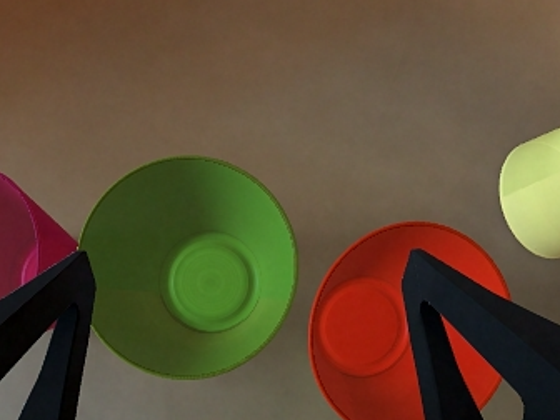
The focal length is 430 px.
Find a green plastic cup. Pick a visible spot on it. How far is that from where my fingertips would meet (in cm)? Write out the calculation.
Where the fingertips would meet: at (249, 268), depth ≈ 11.7 cm
Green plastic cup: at (192, 304), depth ≈ 22.3 cm
Forward = object depth − fingertip depth = 22.3 − 11.7 = 10.6 cm
Right of the fingertips ≈ -2.8 cm
Down from the fingertips ≈ 3.4 cm
Total distance = √(forward² + right² + down²) = √(10.6² + (-2.8)² + 3.4²) = 11.5 cm
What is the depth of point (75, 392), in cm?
10.0
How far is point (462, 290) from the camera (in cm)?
8.4
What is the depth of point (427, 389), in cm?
9.8
